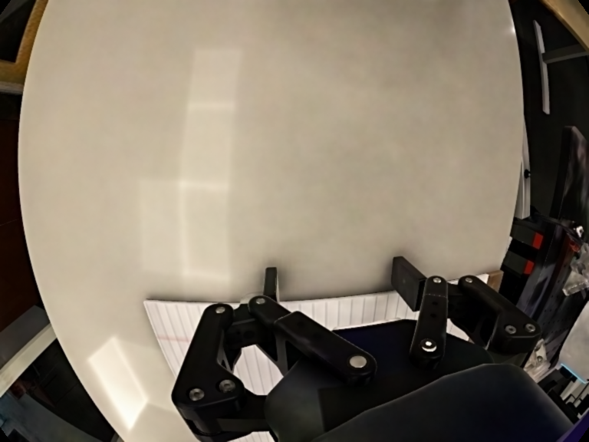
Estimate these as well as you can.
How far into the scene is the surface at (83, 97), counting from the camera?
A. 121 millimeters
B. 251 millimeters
A. 121 millimeters
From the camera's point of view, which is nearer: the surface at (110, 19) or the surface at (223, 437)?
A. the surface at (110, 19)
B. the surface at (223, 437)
B. the surface at (223, 437)
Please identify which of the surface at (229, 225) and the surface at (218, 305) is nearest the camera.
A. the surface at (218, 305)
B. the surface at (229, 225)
A. the surface at (218, 305)
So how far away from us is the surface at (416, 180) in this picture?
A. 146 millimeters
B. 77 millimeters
A. 146 millimeters
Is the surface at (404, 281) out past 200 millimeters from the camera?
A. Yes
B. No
B. No
